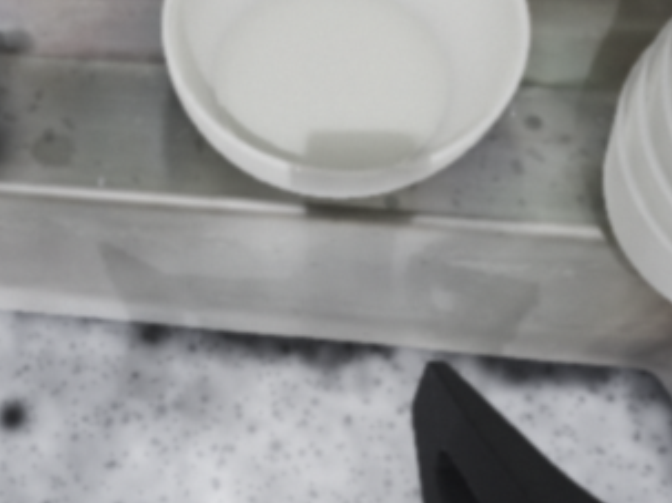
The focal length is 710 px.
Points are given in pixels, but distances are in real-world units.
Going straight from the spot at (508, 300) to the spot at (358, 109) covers 10 centimeters.
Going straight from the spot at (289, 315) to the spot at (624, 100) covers 15 centimeters.
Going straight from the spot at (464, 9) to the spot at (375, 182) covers 7 centimeters.
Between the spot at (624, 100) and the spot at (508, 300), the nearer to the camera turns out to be the spot at (624, 100).
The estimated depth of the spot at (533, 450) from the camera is 10 centimeters.
